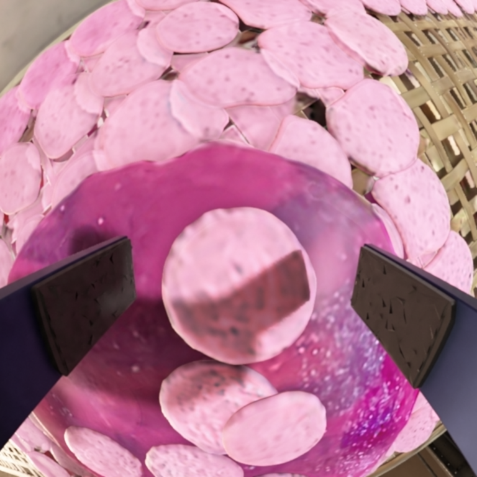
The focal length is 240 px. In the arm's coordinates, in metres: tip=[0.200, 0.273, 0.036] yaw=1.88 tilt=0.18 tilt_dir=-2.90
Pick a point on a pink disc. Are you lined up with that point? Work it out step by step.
Pink disc: pixel (263, 285)
Going straight down, the gripper lands at: (244, 263)
Error right in the picture: about 0.009 m
Error up in the picture: about -0.010 m
Picture right, in the arm's axes = (cos(yaw), sin(yaw)) = (cos(1.88), sin(1.88)) = (-0.304, 0.953)
Picture up, in the arm's axes = (-sin(yaw), cos(yaw)) = (-0.953, -0.304)
Move = error right * picture right + error up * picture up = 0.009 * (-0.304, 0.953) + (-0.010) * (-0.953, -0.304) = (0.007, 0.012) m
Target = tip + move = (0.200, 0.273) + (0.007, 0.012) = (0.207, 0.285) m
Distance to move = sqrt(0.007^2 + 0.012^2) = 0.014 m
Lined up (within 0.02 m)? 0.014 < 0.02, so yes
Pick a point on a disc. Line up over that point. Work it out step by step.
Disc: pixel (128, 16)
Going straight down, the gripper lands at: (244, 263)
Error right in the picture: about -0.109 m
Error up in the picture: about 0.209 m
Picture right, in the arm's axes = (cos(yaw), sin(yaw)) = (cos(1.88), sin(1.88)) = (-0.304, 0.953)
Picture up, in the arm's axes = (-sin(yaw), cos(yaw)) = (-0.953, -0.304)
Move = error right * picture right + error up * picture up = -0.109 * (-0.304, 0.953) + 0.209 * (-0.953, -0.304) = (-0.166, -0.167) m
Target = tip + move = (0.200, 0.273) + (-0.166, -0.167) = (0.034, 0.106) m
Distance to move = sqrt((-0.166)^2 + (-0.167)^2) = 0.235 m
Lined up already (within 0.02 m)? 0.235 >= 0.02, so no
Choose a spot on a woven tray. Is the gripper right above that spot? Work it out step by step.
Woven tray: pixel (459, 120)
Going straight down, the gripper lands at: (244, 263)
Error right in the picture: about 0.208 m
Error up in the picture: about 0.132 m
Picture right, in the arm's axes = (cos(yaw), sin(yaw)) = (cos(1.88), sin(1.88)) = (-0.304, 0.953)
Picture up, in the arm's axes = (-sin(yaw), cos(yaw)) = (-0.953, -0.304)
Move = error right * picture right + error up * picture up = 0.208 * (-0.304, 0.953) + 0.132 * (-0.953, -0.304) = (-0.189, 0.158) m
Target = tip + move = (0.200, 0.273) + (-0.189, 0.158) = (0.011, 0.431) m
Distance to move = sqrt((-0.189)^2 + 0.158^2) = 0.246 m
Lined up (within 0.02 m)? 0.246 >= 0.02, so no
